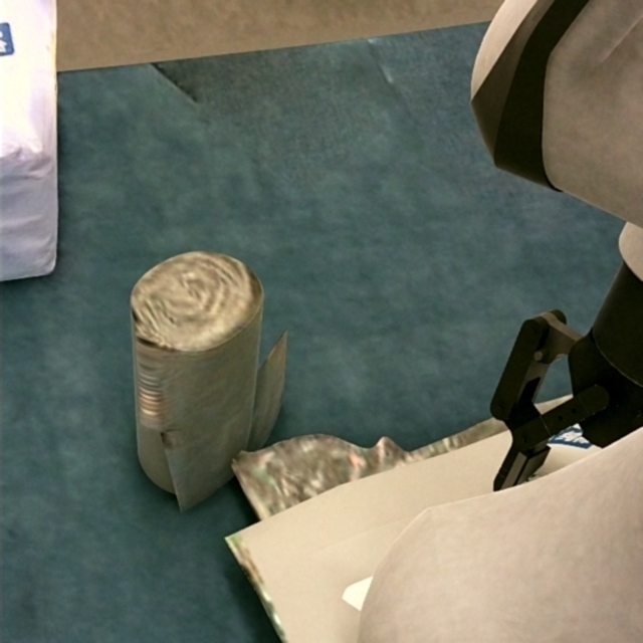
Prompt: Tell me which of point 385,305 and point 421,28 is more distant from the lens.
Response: point 421,28

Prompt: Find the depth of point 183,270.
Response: about 1051 millimeters

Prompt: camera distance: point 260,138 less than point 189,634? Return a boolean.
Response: false

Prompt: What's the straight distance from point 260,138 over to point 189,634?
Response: about 380 millimeters

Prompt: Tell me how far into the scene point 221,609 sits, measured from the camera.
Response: about 1065 millimeters

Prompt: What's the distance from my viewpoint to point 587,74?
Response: about 761 millimeters

